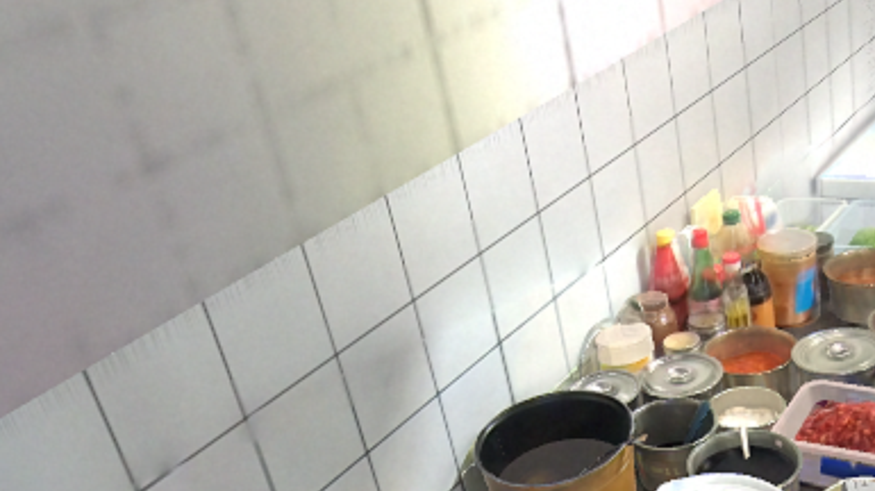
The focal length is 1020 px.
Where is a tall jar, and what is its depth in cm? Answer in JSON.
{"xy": [792, 262], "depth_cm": 183.2}
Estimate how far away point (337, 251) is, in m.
1.246
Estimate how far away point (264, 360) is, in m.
1.178
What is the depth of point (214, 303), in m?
1.112
